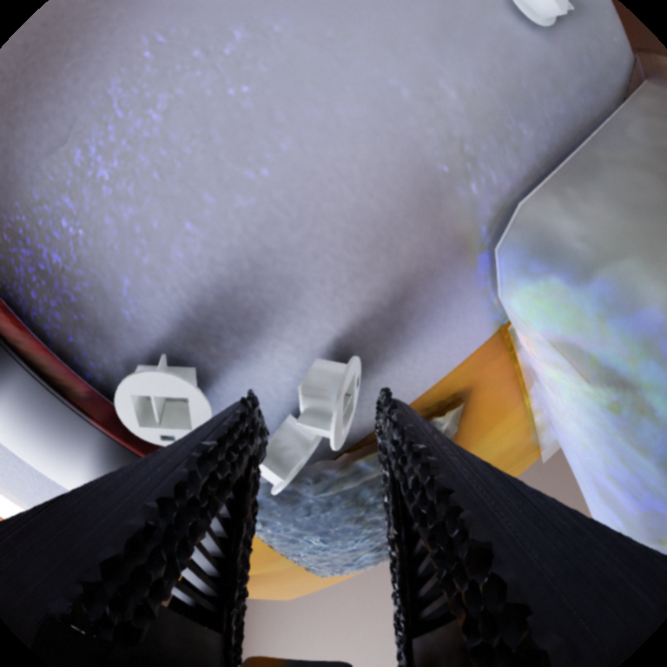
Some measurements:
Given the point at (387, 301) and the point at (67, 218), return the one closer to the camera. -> The point at (67, 218).
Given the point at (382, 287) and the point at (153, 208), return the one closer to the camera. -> The point at (153, 208).
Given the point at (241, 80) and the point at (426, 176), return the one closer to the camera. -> The point at (241, 80).
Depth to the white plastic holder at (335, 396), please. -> Roughly 0.088 meters.
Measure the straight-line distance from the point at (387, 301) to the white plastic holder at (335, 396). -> Roughly 0.038 meters.
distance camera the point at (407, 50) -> Roughly 0.060 meters.
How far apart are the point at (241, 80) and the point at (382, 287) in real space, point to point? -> Roughly 0.077 meters.
